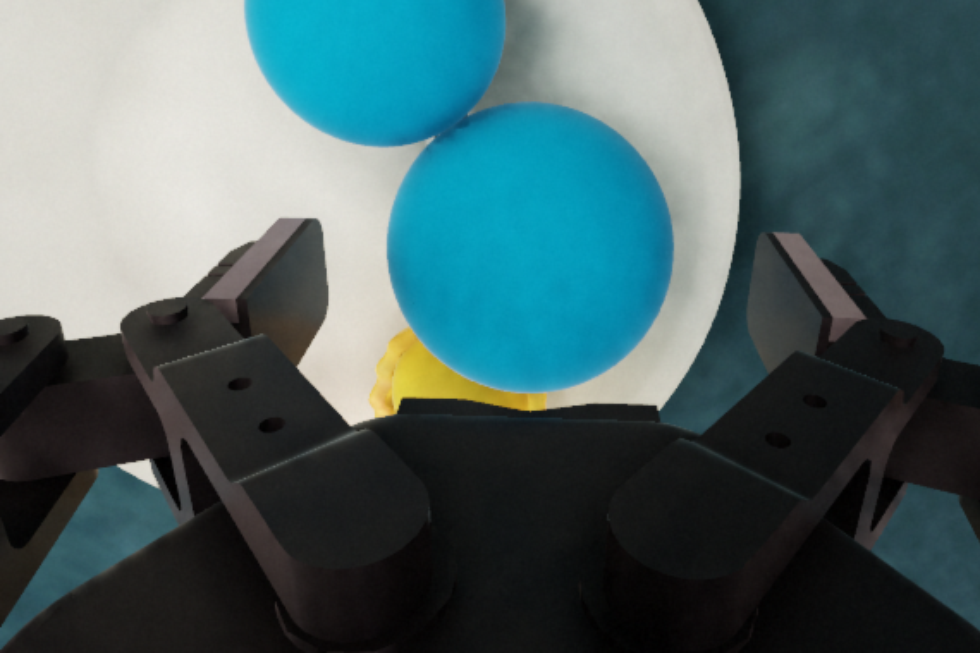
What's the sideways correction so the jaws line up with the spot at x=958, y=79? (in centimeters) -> right by 10.1
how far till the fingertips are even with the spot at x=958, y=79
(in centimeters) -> 4.2
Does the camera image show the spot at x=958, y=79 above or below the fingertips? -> above
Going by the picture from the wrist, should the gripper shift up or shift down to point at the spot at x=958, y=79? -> up
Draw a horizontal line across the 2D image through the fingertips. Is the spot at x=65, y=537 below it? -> yes
